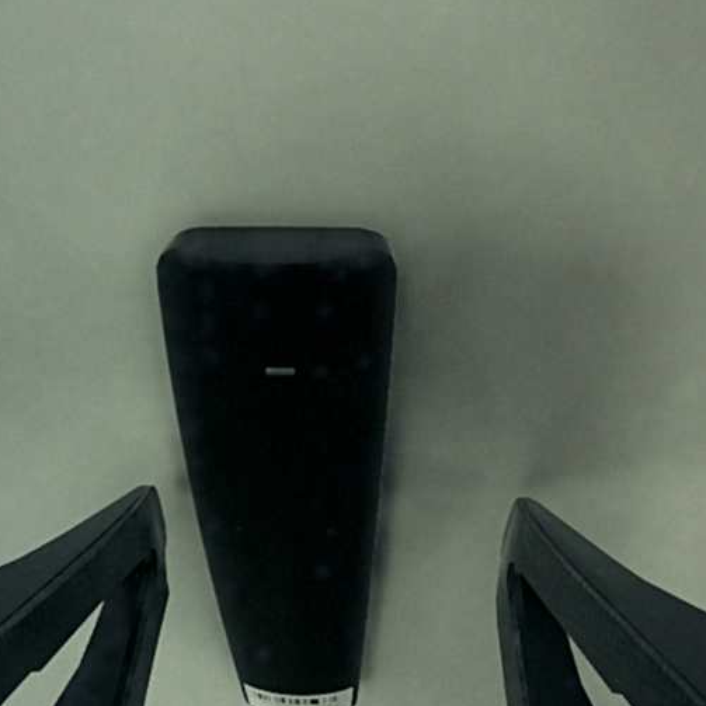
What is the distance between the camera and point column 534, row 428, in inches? approx. 4.0 inches
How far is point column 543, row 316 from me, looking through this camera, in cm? approx. 8.9 centimeters
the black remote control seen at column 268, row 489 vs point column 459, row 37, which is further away the black remote control seen at column 268, row 489
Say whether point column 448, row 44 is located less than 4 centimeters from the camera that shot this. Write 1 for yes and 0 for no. 0
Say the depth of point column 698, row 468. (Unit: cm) approx. 11.2 centimeters
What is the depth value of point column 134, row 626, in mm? approx. 81 millimeters
